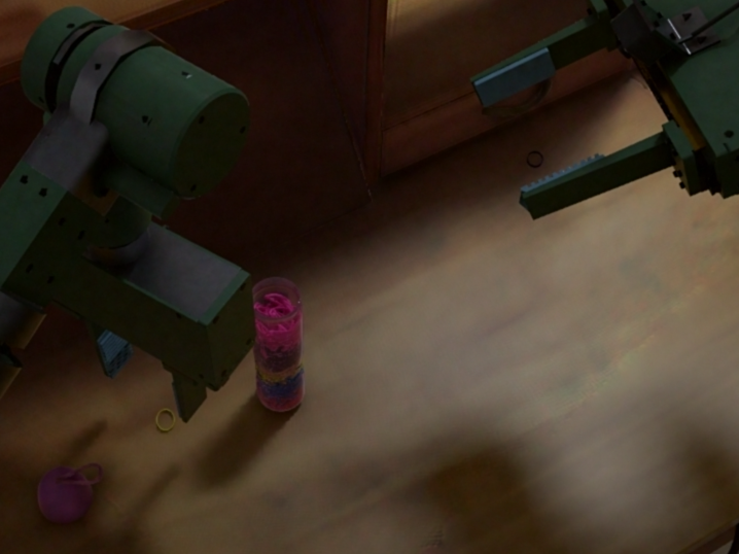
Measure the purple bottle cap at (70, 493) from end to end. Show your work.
Actual span: about 3.8 cm
Edge pixels: (70, 467), (70, 522)
Span in the image = 522 - 467 = 55 px
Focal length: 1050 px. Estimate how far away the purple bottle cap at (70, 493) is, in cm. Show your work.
Depth = focal length * actual span / span in the image = 1050 * 3.8 / 55 = 72.5 cm
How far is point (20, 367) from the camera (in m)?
0.466
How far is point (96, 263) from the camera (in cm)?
58.6
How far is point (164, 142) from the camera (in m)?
0.435
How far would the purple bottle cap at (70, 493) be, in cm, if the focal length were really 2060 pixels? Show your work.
Depth = focal length * actual span / span in the image = 2060 * 3.8 / 55 = 142.3 cm
